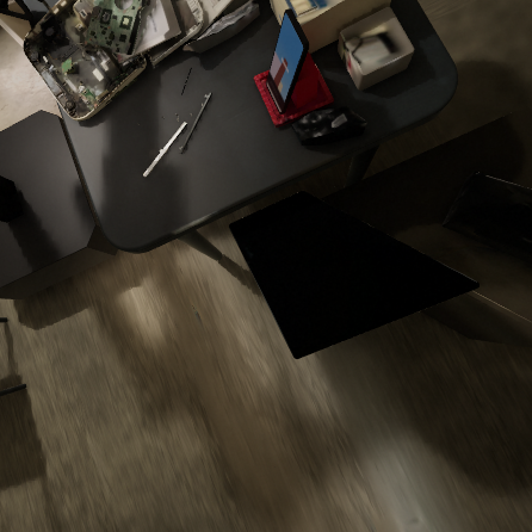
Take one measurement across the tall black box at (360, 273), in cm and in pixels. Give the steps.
True size ≈ 25.4 cm
Edge pixels: (334, 206), (381, 325)
Apparent size = √((381 - 334)² + (325 - 206)²) = 128 px
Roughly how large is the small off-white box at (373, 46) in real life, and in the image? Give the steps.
True size ≈ 11.5 cm
Edge pixels: (360, 20), (389, 77)
Apparent size = √((389 - 360)² + (77 - 20)²) = 64 px
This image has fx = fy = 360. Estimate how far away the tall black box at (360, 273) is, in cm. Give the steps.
Distance = focal length × true size / apparent size = 360 × 25.4 / 128 = 71.4 cm
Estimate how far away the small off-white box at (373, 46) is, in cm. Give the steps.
Distance = focal length × true size / apparent size = 360 × 11.5 / 64 = 64.7 cm
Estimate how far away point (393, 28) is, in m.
0.649
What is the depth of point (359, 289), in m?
0.707
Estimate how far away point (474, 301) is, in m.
0.834
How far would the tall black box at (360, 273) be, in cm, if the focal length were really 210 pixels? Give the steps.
Distance = focal length × true size / apparent size = 210 × 25.4 / 128 = 41.7 cm
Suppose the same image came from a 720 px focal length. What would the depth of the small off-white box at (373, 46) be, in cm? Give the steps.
Distance = focal length × true size / apparent size = 720 × 11.5 / 64 = 129.4 cm
